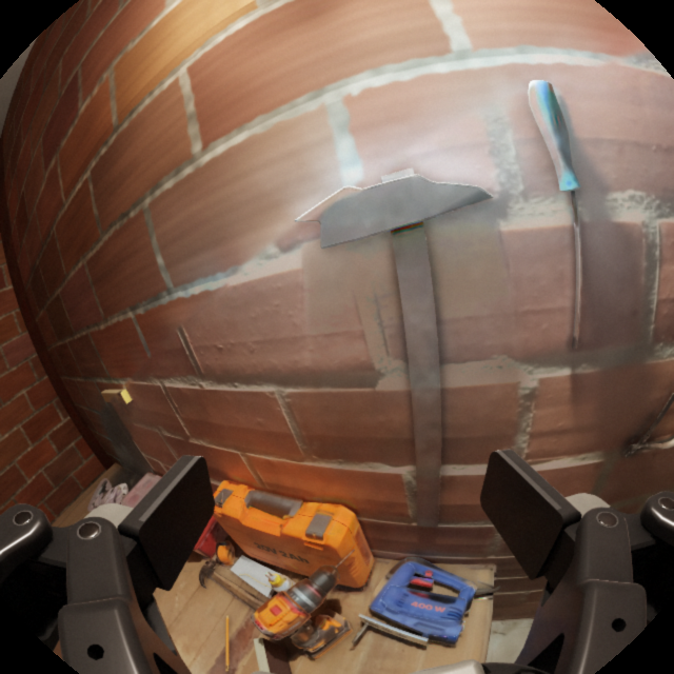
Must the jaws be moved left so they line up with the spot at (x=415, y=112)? no
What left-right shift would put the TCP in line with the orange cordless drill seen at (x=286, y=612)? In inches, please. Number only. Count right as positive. -3.1
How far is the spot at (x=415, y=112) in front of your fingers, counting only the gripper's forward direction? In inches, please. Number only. 5.0
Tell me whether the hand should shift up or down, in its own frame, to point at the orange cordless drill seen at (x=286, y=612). down
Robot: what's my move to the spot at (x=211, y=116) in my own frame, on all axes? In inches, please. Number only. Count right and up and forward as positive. -5.9, +11.1, +7.4
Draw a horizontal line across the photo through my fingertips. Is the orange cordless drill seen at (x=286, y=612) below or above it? below
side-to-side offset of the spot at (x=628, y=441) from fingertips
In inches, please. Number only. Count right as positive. +15.2
